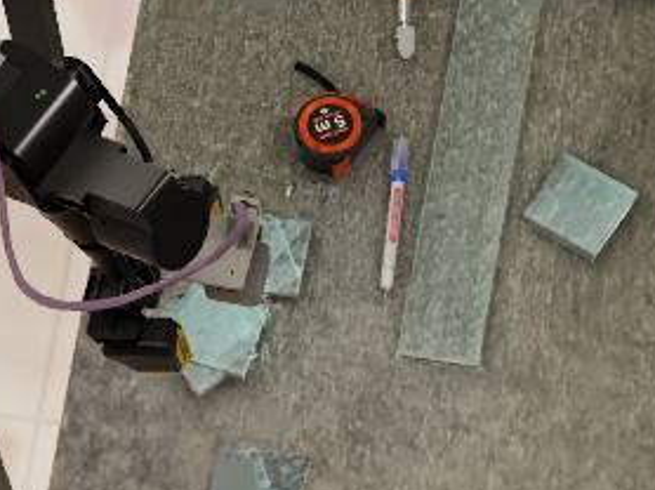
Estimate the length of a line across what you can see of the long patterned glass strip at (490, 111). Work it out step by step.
True size: about 6.5 cm
Endpoints: (443, 103), (520, 117)
Apparent size = sqrt((520 - 443)^2 + (117 - 103)^2) = 78 px
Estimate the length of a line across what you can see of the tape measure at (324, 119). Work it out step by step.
True size: about 6.6 cm
Endpoints: (299, 162), (341, 93)
Apparent size = sqrt((341 - 299)^2 + (162 - 93)^2) = 81 px
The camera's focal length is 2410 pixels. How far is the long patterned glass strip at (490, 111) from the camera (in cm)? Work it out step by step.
Distance = focal length * true size / apparent size = 2410 * 6.5 / 78 = 200.8 cm
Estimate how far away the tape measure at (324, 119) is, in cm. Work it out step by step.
Distance = focal length * true size / apparent size = 2410 * 6.6 / 81 = 196.4 cm
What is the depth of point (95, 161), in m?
1.624
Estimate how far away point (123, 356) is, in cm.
176.1
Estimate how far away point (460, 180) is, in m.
2.001
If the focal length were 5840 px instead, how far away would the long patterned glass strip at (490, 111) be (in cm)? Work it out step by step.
Distance = focal length * true size / apparent size = 5840 * 6.5 / 78 = 486.7 cm
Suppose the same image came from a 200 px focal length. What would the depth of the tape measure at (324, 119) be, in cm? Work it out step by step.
Distance = focal length * true size / apparent size = 200 * 6.6 / 81 = 16.3 cm
